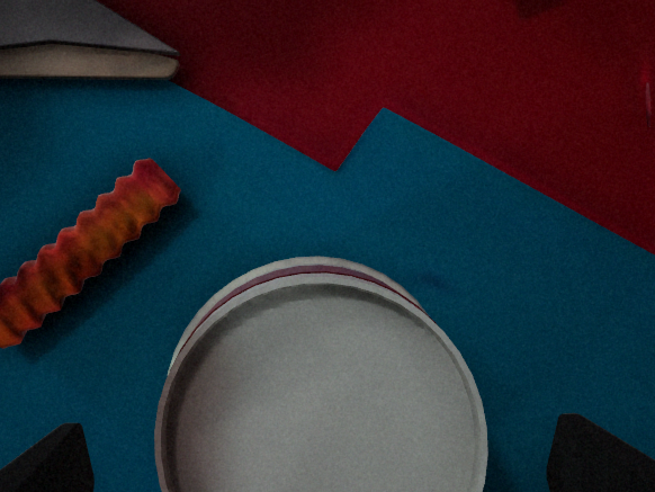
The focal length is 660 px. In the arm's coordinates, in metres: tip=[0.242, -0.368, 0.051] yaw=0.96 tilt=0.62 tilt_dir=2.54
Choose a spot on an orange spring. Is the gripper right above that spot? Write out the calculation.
Orange spring: pixel (64, 260)
Spot straight below the gripper: (312, 404)
Error right in the image ≈ -0.062 m
Error up in the image ≈ 0.038 m
Image right, in the arm's axes = (cos(yaw), sin(yaw)) = (cos(0.96), sin(0.96)) = (0.574, 0.819)
Image up, in the arm's axes = (-sin(yaw), cos(yaw)) = (-0.819, 0.574)
Move = error right × image right + error up × image up = -0.062 × (0.574, 0.819) + 0.038 × (-0.819, 0.574) = (-0.067, -0.029) m
Target = tip + move = (0.242, -0.368) + (-0.067, -0.029) = (0.175, -0.397) m
Length of the move = √((-0.067)² + (-0.029)²) = 0.073 m
Lined up (within 0.02 m)? 0.073 ≥ 0.02, so no
